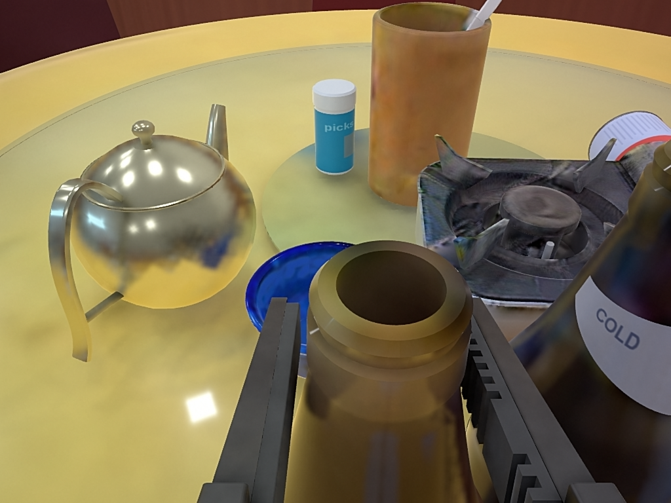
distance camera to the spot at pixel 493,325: 0.106 m
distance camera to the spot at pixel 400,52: 0.409 m
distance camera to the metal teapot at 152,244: 0.318 m
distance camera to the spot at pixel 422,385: 0.077 m
